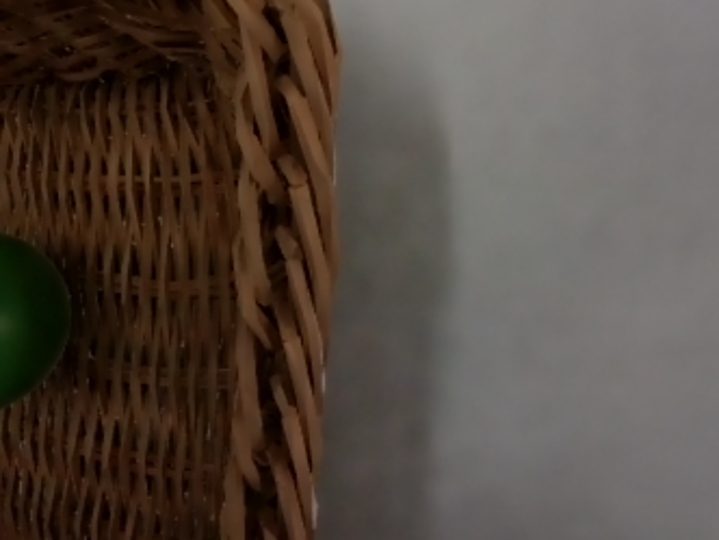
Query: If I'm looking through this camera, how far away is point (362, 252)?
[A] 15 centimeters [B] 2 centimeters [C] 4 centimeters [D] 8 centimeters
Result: A
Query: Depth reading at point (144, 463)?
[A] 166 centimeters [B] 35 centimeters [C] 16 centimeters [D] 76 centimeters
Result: C
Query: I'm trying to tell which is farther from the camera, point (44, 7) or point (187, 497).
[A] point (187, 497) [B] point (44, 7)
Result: A
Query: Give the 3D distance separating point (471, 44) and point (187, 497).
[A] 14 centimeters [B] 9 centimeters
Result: A
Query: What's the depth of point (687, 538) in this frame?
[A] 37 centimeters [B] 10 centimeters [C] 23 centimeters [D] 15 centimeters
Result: D
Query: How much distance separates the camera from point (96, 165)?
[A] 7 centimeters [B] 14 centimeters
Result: B
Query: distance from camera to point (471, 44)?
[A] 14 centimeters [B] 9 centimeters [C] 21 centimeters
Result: A
